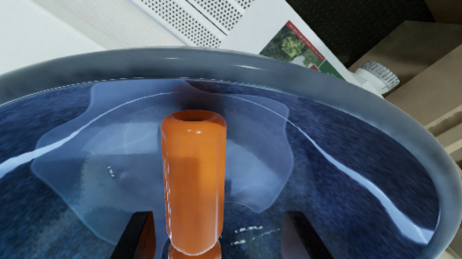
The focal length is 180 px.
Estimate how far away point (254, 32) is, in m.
0.241
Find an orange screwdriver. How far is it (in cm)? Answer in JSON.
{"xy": [188, 215], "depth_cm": 7.9}
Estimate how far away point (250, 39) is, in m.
0.246
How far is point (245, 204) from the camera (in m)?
0.142
